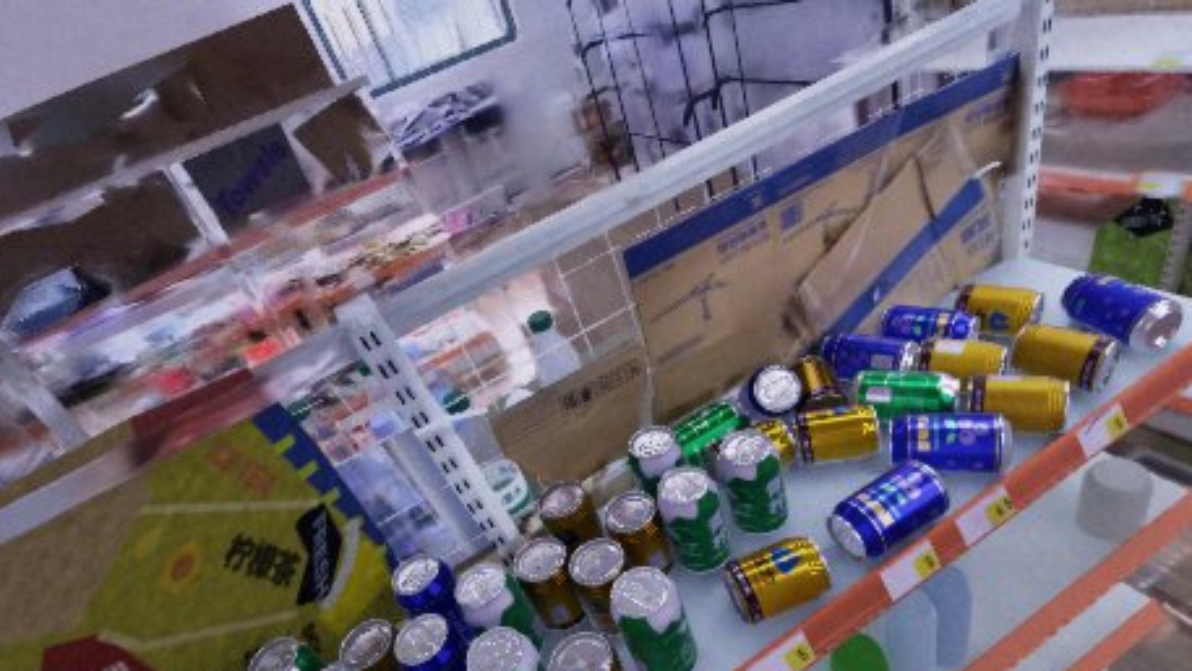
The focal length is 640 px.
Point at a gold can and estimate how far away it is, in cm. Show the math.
Position in the image: (765, 596)
Edges: (730, 597), (824, 559)
Span in the image = √((824 - 730)² + (597 - 559)²) = 101 px
Physical span ≈ 10.5 cm
Depth = focal length · physical span / span in the image = 640 · 10.5 / 101 = 66.5 cm
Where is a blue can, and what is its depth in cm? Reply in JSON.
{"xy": [1104, 298], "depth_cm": 78.4}
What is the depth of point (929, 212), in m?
0.878
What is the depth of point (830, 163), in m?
0.754
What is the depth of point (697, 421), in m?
0.824
